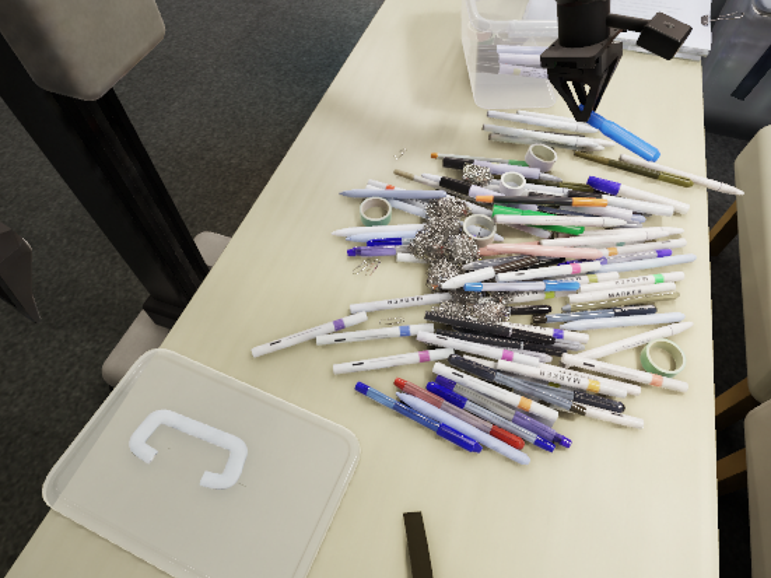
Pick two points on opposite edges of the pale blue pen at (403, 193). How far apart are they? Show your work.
Actual size ≈ 15.0 cm
Edges: (338, 193), (446, 193)
Size in the image = 446 − 338 = 108 px
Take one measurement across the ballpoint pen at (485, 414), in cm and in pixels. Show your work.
Actual size ≈ 14.3 cm
Edges: (426, 385), (553, 448)
Size in the image = √((553 − 426)² + (448 − 385)²) = 142 px
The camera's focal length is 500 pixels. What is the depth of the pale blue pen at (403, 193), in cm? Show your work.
Depth = focal length × actual size ÷ size in the image = 500 × 15.0 ÷ 108 = 69.4 cm
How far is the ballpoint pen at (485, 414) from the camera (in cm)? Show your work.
Depth = focal length × actual size ÷ size in the image = 500 × 14.3 ÷ 142 = 50.4 cm
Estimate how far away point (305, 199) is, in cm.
70.8
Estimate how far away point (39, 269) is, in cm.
155.8
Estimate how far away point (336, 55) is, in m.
2.203
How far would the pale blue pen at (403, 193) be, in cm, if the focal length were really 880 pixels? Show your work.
Depth = focal length × actual size ÷ size in the image = 880 × 15.0 ÷ 108 = 122.2 cm
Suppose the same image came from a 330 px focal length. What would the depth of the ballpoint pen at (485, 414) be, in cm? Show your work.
Depth = focal length × actual size ÷ size in the image = 330 × 14.3 ÷ 142 = 33.2 cm
